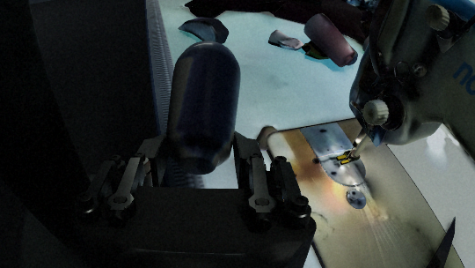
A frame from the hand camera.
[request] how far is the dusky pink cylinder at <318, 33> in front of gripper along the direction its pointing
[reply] around 29.8 cm
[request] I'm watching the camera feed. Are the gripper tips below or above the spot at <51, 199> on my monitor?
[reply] above
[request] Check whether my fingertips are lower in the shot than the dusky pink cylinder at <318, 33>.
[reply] yes
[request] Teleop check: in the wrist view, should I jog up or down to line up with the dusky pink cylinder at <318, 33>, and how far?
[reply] 8.3 cm up
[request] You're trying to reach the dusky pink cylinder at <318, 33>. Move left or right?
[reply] right
